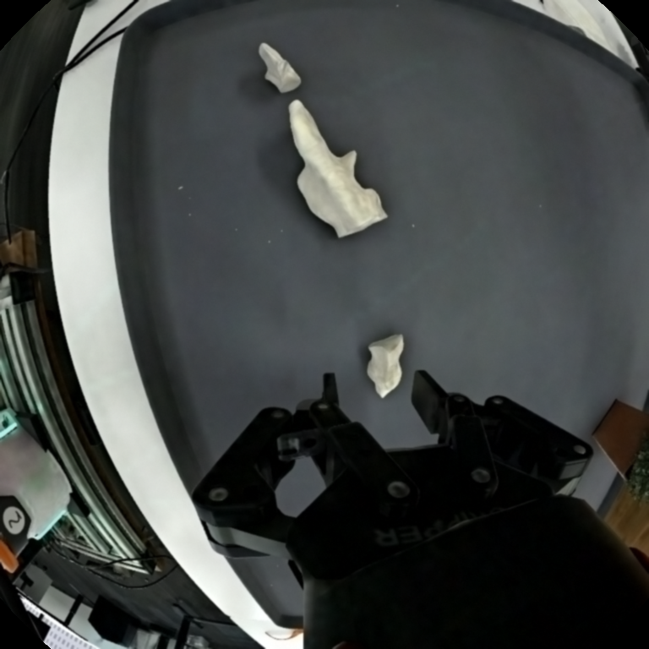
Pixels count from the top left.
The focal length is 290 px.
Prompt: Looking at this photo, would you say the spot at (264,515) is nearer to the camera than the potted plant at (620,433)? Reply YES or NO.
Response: YES

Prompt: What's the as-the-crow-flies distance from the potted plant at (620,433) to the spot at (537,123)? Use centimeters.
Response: 34.5 cm

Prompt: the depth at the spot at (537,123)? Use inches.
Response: 6.2 in

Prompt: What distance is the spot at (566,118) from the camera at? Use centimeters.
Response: 15.5 cm

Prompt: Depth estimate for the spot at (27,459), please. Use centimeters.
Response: 19.7 cm

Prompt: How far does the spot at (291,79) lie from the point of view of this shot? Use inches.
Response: 5.6 in

